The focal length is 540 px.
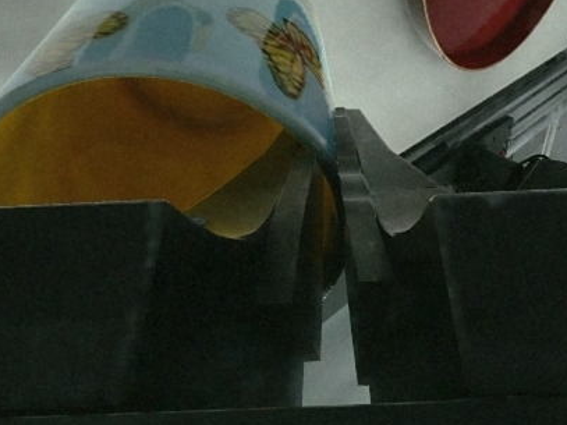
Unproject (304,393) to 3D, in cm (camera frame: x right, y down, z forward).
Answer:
(2.6, 20.3, 65.3)

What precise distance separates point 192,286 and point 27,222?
1.2 centimetres

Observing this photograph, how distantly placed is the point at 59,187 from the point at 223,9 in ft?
0.24

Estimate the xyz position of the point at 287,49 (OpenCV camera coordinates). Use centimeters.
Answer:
(0.1, -3.8, 12.3)

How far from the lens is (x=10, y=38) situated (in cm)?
25.3

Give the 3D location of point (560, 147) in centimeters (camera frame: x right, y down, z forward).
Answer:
(47.2, -11.1, 87.9)

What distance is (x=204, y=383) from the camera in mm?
46

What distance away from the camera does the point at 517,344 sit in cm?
3.1

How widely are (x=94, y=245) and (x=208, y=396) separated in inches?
0.72

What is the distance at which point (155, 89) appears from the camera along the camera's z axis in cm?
21.7

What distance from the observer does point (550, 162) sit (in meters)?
0.56

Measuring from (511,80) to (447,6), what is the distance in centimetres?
22.1

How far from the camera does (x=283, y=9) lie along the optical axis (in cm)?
14.1

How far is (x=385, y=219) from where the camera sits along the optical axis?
72 millimetres

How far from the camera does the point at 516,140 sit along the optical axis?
0.75m

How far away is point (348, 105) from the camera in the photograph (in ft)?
1.46
